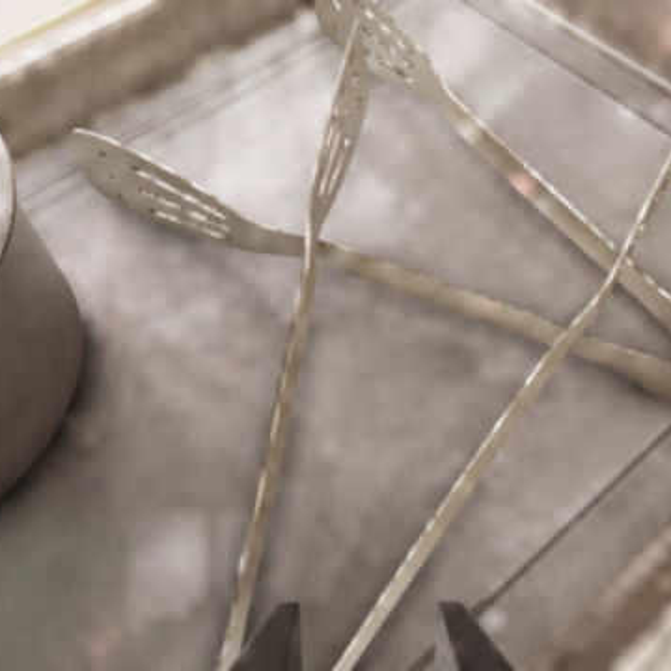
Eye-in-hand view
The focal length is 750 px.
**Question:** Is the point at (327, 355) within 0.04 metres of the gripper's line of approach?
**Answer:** No

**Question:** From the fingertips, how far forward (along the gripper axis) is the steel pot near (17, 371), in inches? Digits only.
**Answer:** 6.5

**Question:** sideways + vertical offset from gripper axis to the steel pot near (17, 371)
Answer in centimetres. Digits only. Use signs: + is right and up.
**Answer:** -12.4, -3.9

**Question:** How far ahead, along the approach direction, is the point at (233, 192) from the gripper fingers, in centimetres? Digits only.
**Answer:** 29.2

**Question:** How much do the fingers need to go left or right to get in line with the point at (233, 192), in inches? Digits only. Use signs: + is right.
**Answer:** -2.5

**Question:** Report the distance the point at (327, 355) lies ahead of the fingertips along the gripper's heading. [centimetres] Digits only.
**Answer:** 21.2

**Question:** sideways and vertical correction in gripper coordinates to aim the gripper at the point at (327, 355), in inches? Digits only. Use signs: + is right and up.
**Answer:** -0.6, -2.1

